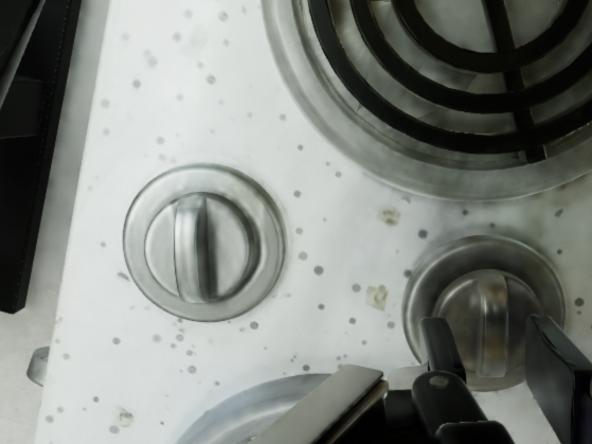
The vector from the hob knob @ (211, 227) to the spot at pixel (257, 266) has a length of 0.02 m.
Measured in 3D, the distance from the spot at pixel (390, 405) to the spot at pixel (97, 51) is 0.75 m.
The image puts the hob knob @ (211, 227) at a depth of 0.17 m.
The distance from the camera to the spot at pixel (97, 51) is 0.76 m.
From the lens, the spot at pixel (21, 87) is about 0.69 m away.
